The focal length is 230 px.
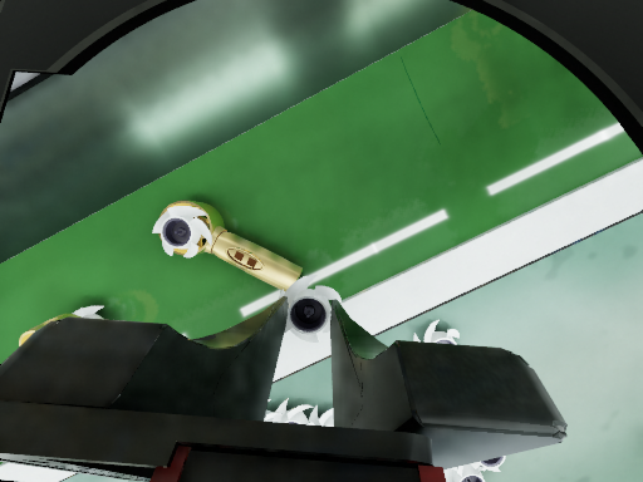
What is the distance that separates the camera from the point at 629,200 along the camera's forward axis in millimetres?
200

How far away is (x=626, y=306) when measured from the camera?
210 mm

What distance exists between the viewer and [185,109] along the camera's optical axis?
206 millimetres

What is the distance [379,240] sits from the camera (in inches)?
8.43

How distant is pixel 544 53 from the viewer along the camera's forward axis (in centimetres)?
19.7

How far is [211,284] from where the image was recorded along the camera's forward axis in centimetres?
22.1

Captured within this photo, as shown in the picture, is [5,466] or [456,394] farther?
[5,466]

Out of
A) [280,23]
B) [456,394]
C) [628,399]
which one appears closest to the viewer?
[456,394]

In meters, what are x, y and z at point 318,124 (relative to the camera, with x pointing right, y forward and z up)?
(-0.003, 0.206, 0.104)

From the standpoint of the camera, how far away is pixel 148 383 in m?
0.034

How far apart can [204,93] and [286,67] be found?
0.253 ft

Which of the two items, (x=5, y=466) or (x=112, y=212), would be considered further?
(x=5, y=466)

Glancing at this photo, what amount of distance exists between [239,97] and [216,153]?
5.3cm

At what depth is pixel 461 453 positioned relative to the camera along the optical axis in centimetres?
3.8

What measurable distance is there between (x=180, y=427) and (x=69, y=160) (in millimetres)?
300

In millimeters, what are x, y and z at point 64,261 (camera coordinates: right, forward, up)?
(-247, 221, -20)

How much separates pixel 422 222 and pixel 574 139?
0.149 meters
